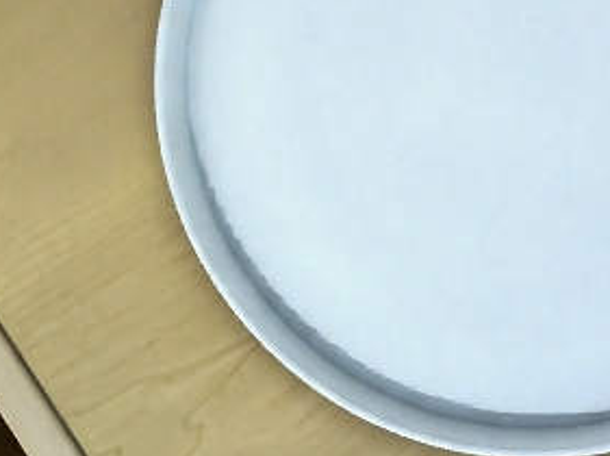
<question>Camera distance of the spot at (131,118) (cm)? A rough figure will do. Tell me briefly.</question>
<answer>The camera is 54 centimetres from the spot at (131,118).</answer>
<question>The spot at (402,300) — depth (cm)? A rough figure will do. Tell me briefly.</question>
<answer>Its depth is about 50 centimetres.</answer>
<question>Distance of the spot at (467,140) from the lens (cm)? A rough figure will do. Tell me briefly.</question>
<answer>Close to 50 centimetres.</answer>
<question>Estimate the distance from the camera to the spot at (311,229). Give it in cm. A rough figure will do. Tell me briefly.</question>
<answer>Estimated at 51 centimetres.</answer>
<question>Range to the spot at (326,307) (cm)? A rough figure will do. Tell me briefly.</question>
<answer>The camera is 51 centimetres from the spot at (326,307).</answer>
